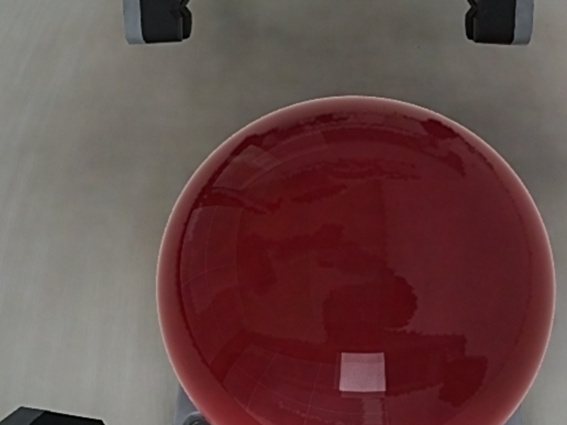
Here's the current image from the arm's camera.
pixel (259, 238) camera distance (inches) ... 3.9
pixel (64, 98)/the red button seen at (348, 219) farther from lens ... pixel (64, 98)
distance from camera to pixel (260, 401) (inches) ... 3.8
pixel (469, 110) distance from lens (inches) ... 7.9
